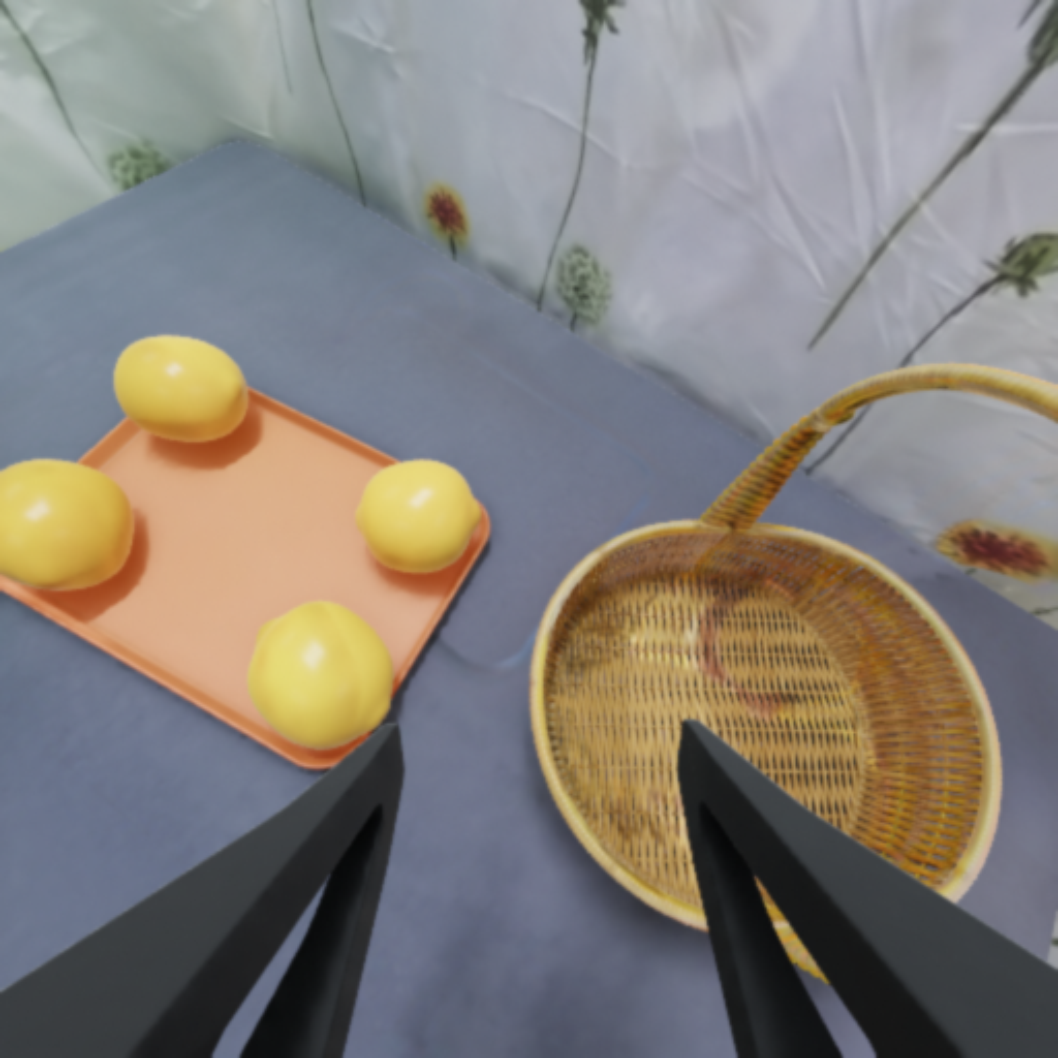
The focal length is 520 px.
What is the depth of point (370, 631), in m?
0.32
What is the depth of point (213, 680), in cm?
34.5
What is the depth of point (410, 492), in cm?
33.0
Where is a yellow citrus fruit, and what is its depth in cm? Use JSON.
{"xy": [416, 501], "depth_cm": 32.9}
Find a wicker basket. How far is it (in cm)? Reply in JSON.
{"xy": [738, 511], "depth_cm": 32.0}
